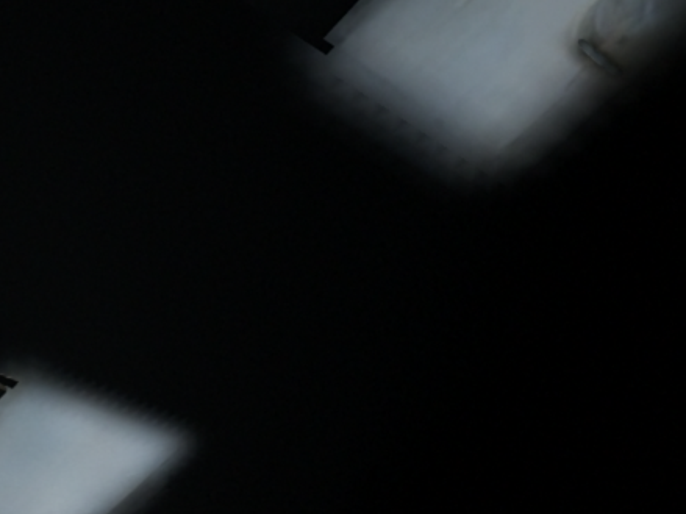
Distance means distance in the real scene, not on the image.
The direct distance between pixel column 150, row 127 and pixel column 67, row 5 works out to 0.7 feet.
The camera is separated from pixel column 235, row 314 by 6.7 feet.
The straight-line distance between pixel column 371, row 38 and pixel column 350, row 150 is 0.6 feet.
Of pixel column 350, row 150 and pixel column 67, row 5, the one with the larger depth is pixel column 350, row 150.
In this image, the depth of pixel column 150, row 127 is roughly 5.8 feet.
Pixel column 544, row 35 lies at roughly 5.9 feet from the camera.
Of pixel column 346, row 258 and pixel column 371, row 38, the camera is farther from pixel column 346, row 258.
